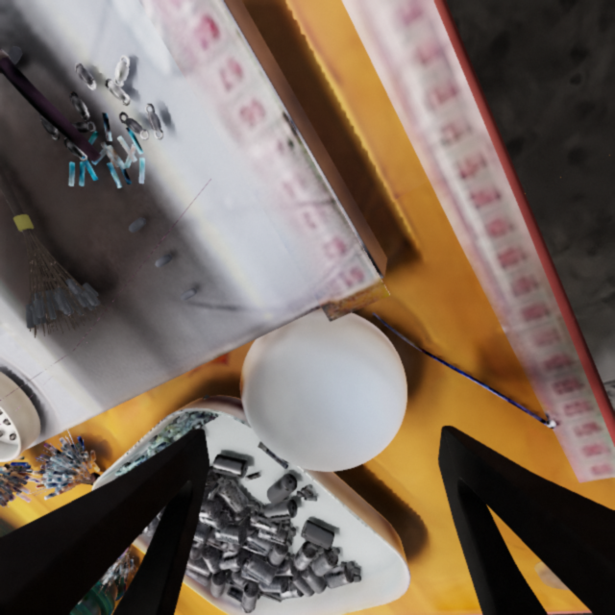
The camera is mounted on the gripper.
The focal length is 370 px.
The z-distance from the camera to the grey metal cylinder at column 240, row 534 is 18.3 cm.
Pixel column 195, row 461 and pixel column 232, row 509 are 10.3 cm apart.
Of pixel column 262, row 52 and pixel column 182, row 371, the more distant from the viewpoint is pixel column 182, row 371.
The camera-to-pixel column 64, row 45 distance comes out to 9.6 cm.
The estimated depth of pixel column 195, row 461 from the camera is 10.2 cm.
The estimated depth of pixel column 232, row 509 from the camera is 18.5 cm.
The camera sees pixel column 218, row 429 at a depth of 17.2 cm.
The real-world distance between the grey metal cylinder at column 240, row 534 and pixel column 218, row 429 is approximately 5.9 cm.
